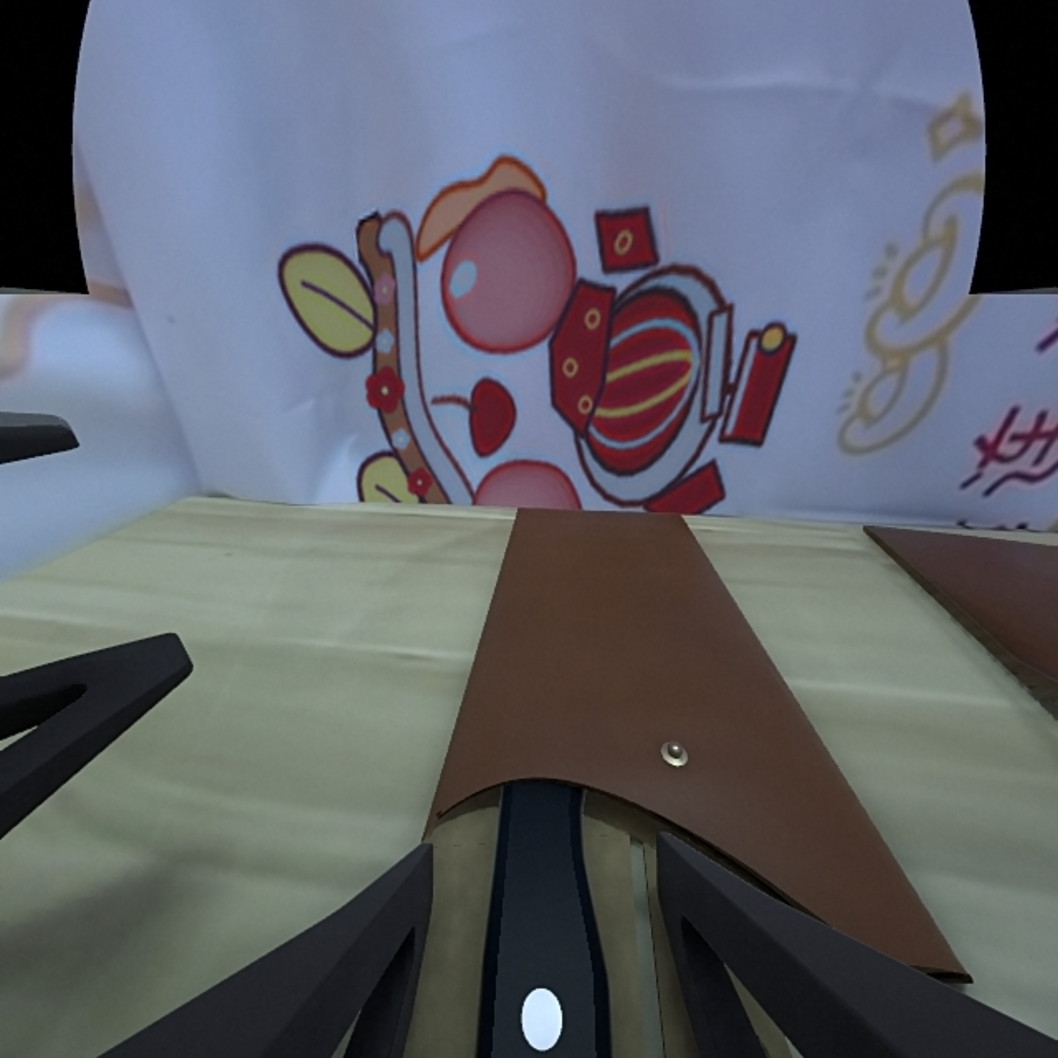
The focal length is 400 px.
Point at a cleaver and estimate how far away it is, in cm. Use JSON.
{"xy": [544, 987], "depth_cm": 7.7}
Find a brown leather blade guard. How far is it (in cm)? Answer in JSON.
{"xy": [1017, 605], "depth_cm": 18.2}
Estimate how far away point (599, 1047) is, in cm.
7.1
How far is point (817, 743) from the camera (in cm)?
12.7
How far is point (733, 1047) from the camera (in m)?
0.06
